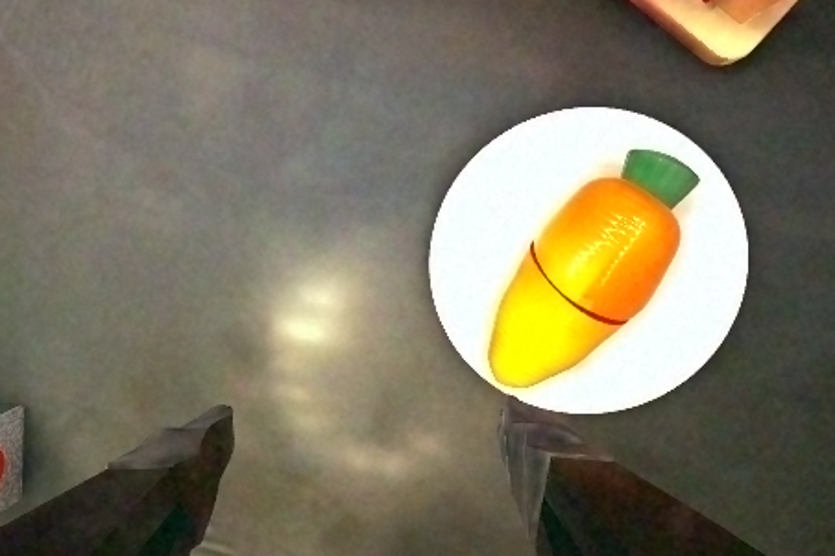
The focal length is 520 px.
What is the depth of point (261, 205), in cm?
18.7
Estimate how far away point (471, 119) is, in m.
0.178
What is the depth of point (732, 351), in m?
0.175
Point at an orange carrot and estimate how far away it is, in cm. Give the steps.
Pixel: (592, 248)
Edges: (573, 302), (660, 151)
Apparent span = √((660 - 573)² + (302 - 151)²) = 174 px
Physical span ≈ 4.8 cm
Distance from the camera = focal length · physical span / apparent span = 520 · 4.8 / 174 = 14.3 cm
